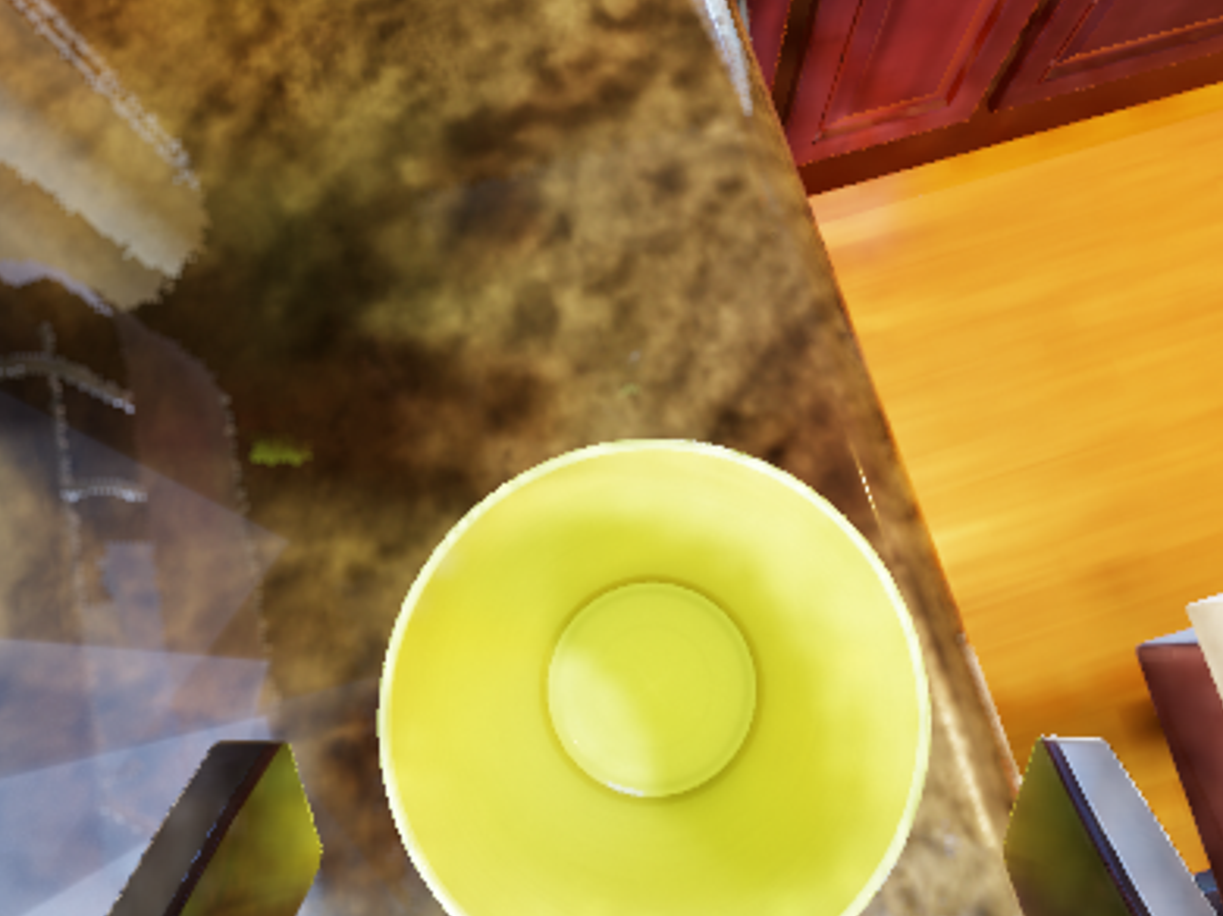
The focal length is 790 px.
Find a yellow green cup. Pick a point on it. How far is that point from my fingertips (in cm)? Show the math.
Where the fingertips would meet: pixel (656, 719), depth ≈ 10.7 cm
Yellow green cup: pixel (675, 613), depth ≈ 19.5 cm
Ahead = object depth - fingertip depth = 19.5 - 10.7 = 8.8 cm
Right of the fingertips ≈ 0.5 cm
Down from the fingertips ≈ -0.2 cm
Total distance = √(ahead² + right² + down²) = √(8.8² + 0.5² + (-0.2)²) = 8.8 cm
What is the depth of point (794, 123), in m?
0.978
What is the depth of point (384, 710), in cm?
10.9
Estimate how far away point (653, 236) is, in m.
0.218
